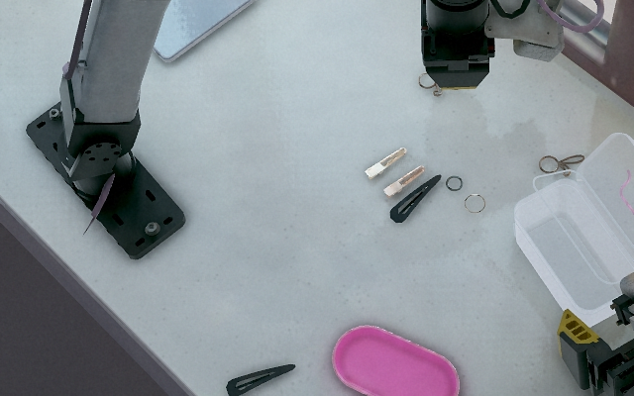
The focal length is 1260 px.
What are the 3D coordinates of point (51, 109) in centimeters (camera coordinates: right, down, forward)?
(-27.9, -9.3, 132.4)

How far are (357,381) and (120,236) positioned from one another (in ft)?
0.916

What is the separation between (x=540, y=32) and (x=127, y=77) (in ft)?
1.244

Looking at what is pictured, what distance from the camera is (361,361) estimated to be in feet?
3.859

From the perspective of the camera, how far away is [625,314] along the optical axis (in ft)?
3.426

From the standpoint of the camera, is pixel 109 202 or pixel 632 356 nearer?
pixel 632 356

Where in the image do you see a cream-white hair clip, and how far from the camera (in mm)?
(369, 172), 1255 mm

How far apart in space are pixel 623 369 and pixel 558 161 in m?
0.259

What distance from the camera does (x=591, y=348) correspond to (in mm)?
1086

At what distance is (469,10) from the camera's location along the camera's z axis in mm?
1121

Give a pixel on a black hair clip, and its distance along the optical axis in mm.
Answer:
(286, 368), 1180 mm

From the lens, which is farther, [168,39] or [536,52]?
[168,39]

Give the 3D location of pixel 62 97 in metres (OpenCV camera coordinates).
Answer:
(-0.238, -0.094, 1.183)

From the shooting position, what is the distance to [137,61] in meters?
1.092

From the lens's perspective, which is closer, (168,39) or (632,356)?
(632,356)

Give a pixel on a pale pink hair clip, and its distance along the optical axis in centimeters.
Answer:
(397, 188), 124.6 centimeters

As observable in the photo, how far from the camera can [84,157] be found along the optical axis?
117.6 cm

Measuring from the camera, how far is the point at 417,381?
45.78 inches

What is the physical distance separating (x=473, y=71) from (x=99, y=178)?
1.234 ft

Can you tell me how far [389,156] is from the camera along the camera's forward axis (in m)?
1.266
